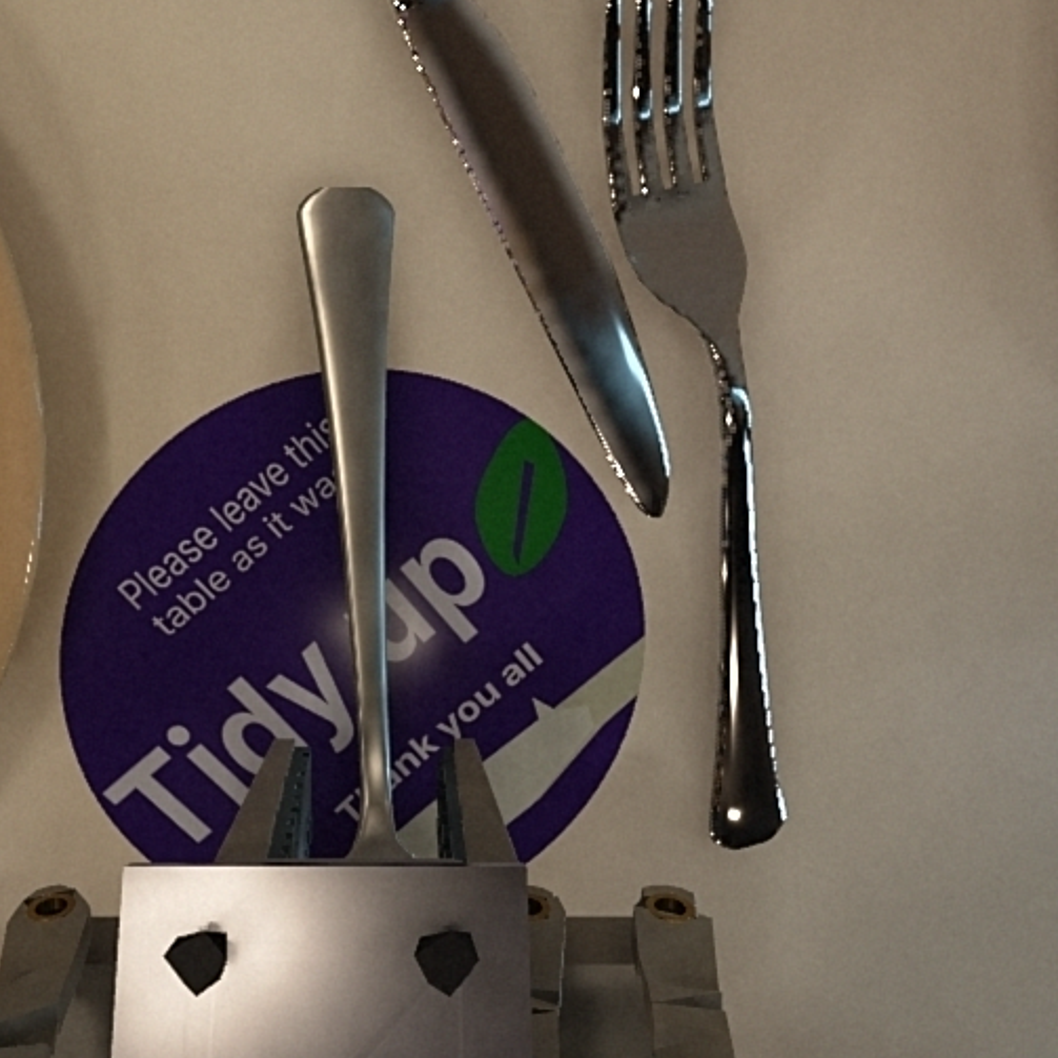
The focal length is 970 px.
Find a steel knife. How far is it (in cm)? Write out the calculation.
Position in the image: (606, 343)
Endpoints: (438, 113), (524, 71)
Span in the image = √((524 - 438)² + (113 - 71)²) = 96 px
Real span ≈ 1.8 cm
Depth = focal length × real span / span in the image = 970 × 1.8 / 96 = 18.2 cm
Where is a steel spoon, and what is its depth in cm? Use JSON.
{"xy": [331, 228], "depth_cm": 18.7}
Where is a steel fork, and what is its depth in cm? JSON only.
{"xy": [672, 249], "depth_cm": 19.4}
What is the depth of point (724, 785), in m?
0.22
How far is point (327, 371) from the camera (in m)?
0.19
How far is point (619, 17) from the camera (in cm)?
18.2
